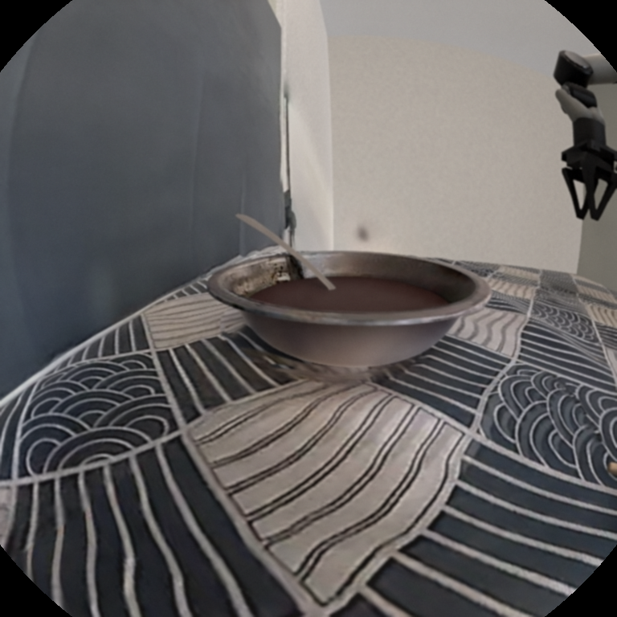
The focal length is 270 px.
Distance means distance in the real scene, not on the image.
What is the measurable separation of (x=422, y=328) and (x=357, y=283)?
10.2cm

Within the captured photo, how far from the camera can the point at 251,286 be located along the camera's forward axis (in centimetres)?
17.0

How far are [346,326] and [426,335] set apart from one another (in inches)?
1.34

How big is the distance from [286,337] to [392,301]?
75 millimetres

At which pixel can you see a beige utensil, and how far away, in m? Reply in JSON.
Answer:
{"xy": [243, 218], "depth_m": 0.251}

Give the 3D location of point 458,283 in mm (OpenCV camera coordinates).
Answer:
(89, -15, 142)

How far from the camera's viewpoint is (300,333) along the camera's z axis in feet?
0.316

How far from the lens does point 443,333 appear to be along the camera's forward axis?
104 mm

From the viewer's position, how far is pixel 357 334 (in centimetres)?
9.0

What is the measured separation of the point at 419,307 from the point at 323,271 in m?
0.092

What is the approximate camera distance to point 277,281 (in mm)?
192

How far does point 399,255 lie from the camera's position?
0.645ft

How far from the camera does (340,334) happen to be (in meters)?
0.091

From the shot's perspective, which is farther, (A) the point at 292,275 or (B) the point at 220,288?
(A) the point at 292,275

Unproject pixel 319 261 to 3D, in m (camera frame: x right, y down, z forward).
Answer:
(0.009, -0.037, 0.211)

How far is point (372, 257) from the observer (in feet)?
0.680

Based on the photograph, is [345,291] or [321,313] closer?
[321,313]

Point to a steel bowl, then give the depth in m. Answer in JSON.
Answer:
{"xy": [391, 308], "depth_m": 0.139}

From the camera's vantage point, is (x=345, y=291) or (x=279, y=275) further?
(x=279, y=275)
